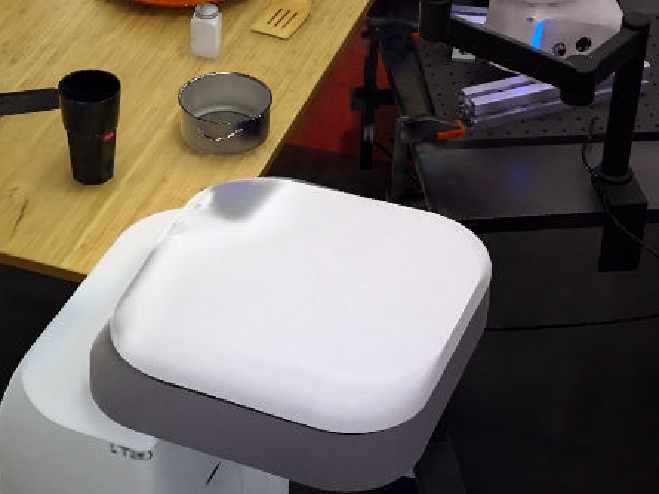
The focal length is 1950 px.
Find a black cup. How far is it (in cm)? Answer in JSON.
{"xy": [98, 110], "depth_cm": 235.0}
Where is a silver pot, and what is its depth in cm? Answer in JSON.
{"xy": [206, 117], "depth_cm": 254.5}
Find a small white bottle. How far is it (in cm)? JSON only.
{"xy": [202, 37], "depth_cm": 265.0}
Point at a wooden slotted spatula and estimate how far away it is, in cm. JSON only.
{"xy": [277, 14], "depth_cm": 275.4}
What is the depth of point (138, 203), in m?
2.399
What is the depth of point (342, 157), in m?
3.907
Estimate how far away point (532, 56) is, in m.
2.187
